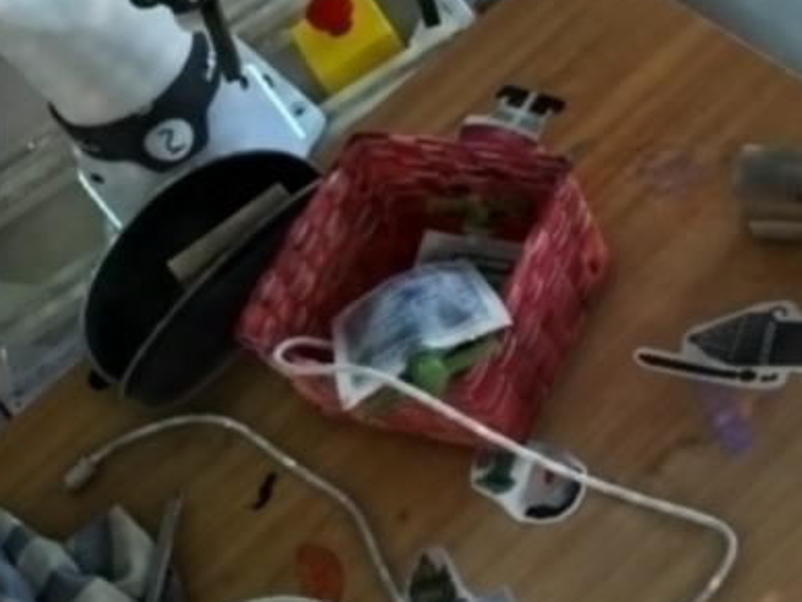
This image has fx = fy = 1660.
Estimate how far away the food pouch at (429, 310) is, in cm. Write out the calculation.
True span ≈ 7.7 cm
Edge pixels: (335, 358), (485, 283)
Span in pixels = sqrt((485 - 335)^2 + (358 - 283)^2) = 168 px
Distance = focal length * true span / span in pixels = 1660 * 7.7 / 168 = 76.1 cm
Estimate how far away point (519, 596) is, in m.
0.756
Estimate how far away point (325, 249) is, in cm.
83.1
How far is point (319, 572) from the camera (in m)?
0.799
